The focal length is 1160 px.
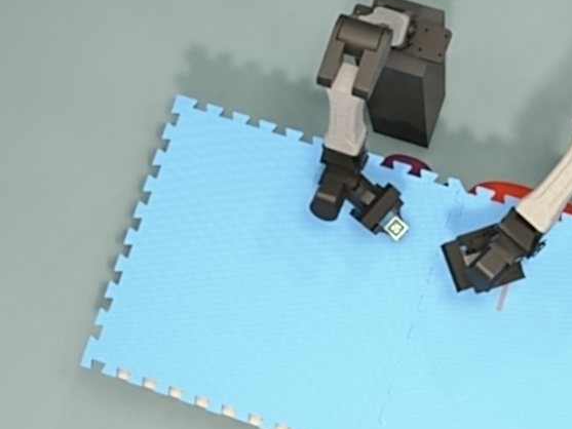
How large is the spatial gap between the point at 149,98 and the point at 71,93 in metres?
0.205

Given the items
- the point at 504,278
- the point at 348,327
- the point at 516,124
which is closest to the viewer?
the point at 504,278

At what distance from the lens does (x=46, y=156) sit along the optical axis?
295.8cm

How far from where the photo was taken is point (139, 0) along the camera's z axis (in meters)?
3.000

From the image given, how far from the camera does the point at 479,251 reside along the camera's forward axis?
81.49 inches

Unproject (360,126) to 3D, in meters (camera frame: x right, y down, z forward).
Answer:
(0.131, -0.153, 2.031)

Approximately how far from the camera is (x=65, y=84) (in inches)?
117.59

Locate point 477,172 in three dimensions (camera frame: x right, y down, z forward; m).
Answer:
(0.459, -0.100, 2.783)

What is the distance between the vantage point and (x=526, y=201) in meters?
1.879

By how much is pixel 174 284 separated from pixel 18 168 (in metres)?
0.824

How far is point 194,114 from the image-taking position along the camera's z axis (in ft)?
7.811

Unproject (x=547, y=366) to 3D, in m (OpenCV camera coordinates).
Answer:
(0.498, 0.290, 2.192)

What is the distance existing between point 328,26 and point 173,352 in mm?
1017

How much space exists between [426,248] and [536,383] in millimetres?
333

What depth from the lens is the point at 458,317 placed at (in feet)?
7.323

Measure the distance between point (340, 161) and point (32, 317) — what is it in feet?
3.710

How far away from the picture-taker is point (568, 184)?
1830 mm

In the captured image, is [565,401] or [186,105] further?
[186,105]

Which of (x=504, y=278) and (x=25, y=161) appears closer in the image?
(x=504, y=278)

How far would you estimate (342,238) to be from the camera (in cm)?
229.2

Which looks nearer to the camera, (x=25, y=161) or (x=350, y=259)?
(x=350, y=259)

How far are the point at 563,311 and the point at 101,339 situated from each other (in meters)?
0.909

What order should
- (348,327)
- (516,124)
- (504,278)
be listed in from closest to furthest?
(504,278), (348,327), (516,124)
